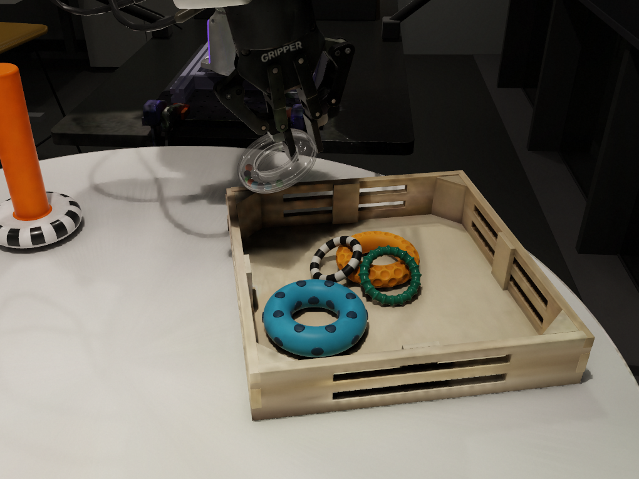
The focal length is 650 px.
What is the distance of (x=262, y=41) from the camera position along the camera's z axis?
545mm

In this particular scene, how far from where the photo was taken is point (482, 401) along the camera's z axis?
0.547m

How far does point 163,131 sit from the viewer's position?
1.019m

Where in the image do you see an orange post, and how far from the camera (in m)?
[18,158], 0.689 m

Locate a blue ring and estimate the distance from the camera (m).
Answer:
[281,310], 0.594 m

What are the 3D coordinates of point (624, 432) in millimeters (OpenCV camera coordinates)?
(240, 152, 522)

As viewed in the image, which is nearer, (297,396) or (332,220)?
(297,396)

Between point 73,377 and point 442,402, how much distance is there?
31.6 cm

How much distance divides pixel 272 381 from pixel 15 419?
0.214 metres

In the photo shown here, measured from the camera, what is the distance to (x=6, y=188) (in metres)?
0.844

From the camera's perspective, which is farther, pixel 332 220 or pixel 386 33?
pixel 386 33

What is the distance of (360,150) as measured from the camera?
1.043m

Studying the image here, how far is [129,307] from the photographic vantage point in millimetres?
641

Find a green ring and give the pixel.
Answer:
[368,259]

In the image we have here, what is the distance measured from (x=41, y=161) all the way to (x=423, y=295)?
0.581 metres

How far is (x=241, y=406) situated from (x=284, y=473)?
0.247 ft

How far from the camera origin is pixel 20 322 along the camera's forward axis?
619mm

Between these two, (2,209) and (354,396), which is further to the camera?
(2,209)

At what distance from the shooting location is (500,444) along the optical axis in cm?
50.9

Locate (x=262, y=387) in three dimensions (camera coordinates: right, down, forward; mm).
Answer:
(-44, 114, 503)
